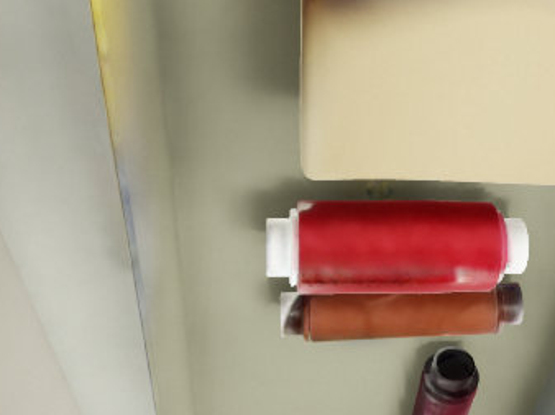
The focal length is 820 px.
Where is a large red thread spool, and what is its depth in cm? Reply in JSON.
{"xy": [411, 259], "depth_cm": 17.8}
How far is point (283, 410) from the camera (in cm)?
25.1
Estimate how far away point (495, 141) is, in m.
0.144
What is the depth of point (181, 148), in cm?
17.6
